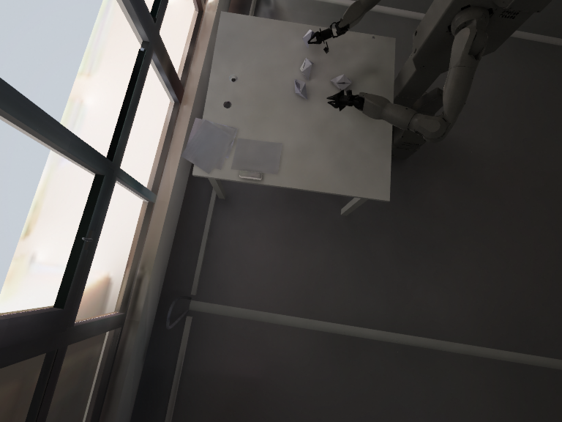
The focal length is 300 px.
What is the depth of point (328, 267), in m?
2.470
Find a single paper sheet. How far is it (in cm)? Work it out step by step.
Location: (269, 161)
Endpoints: (234, 153), (280, 158)
Size in the image = √((280 - 234)² + (158 - 153)²) = 46 px
True size ≈ 28.6 cm
Distance = focal length · true size / size in the image = 300 · 28.6 / 46 = 186.5 cm
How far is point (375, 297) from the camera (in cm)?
243.7
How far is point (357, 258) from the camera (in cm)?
249.9
